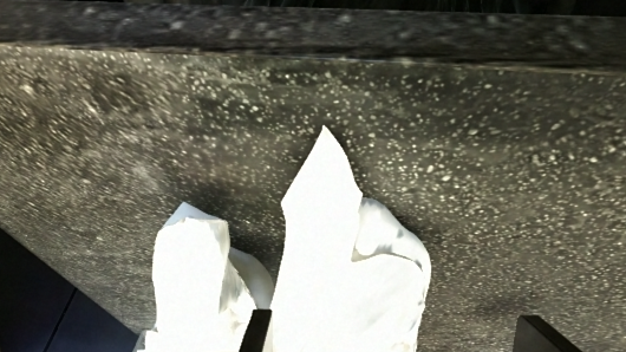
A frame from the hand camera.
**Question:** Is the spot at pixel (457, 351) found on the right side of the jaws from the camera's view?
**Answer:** yes

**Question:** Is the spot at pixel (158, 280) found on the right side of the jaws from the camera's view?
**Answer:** no

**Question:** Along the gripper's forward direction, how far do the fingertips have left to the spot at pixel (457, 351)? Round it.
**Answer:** 9 inches

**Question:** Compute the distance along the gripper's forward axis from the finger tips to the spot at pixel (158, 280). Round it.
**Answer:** 3 inches

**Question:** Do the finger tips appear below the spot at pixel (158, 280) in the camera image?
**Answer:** yes

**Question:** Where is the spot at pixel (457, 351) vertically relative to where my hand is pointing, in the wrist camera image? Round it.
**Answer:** 5 inches down

